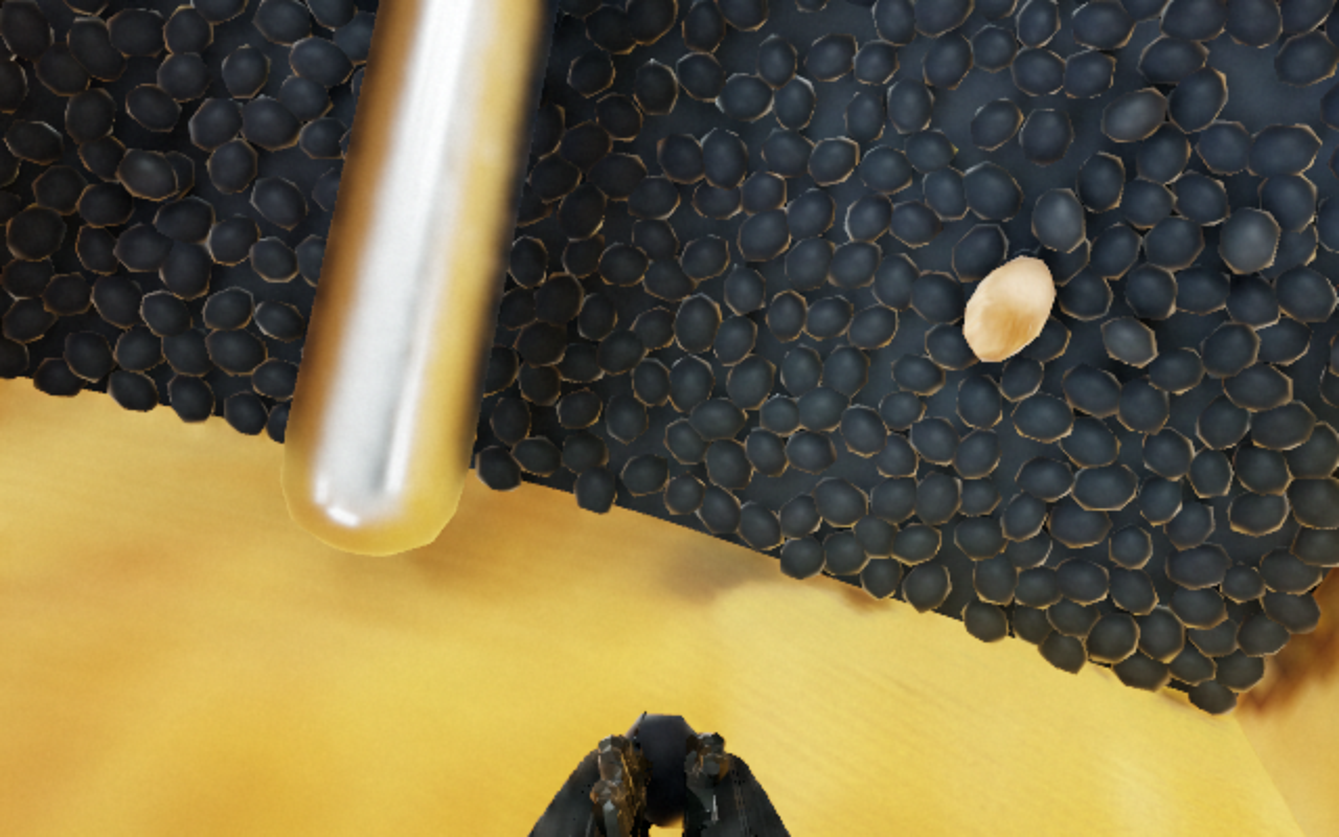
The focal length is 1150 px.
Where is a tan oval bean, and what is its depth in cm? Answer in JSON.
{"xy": [1030, 287], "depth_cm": 16.9}
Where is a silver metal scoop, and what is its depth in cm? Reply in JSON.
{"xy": [434, 264], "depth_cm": 13.9}
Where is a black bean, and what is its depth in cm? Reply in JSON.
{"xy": [1256, 235], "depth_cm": 16.1}
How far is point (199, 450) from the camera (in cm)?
18.6
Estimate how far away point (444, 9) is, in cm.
13.6
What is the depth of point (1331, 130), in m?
0.16
